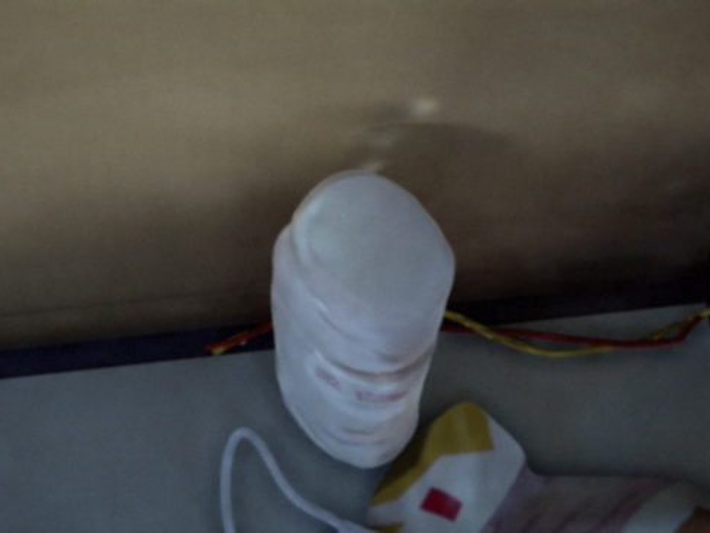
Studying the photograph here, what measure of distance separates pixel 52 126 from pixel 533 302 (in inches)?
10.87

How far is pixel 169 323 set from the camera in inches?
30.61

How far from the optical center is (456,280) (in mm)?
784

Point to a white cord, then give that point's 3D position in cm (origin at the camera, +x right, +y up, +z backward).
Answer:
(259,443), at (-3.9, -7.1, -72.7)

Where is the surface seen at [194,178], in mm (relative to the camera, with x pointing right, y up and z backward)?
(-58, 32, -650)

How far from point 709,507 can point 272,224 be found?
0.219 m

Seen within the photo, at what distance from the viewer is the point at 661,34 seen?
59.0cm

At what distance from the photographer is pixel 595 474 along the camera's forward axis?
76.6 cm

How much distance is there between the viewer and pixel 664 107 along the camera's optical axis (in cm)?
64.4

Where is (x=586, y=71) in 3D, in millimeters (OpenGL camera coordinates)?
(78, 66, -609)

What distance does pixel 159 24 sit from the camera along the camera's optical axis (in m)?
0.540

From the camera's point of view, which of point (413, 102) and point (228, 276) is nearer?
point (413, 102)

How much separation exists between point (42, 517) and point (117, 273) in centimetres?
10.9

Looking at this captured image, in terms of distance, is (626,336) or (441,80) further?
(626,336)

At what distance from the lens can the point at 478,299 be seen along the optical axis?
794 millimetres

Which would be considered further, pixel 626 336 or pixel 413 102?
pixel 626 336

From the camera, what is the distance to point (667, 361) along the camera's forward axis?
78.6 centimetres

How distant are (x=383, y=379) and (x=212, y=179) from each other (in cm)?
9.6
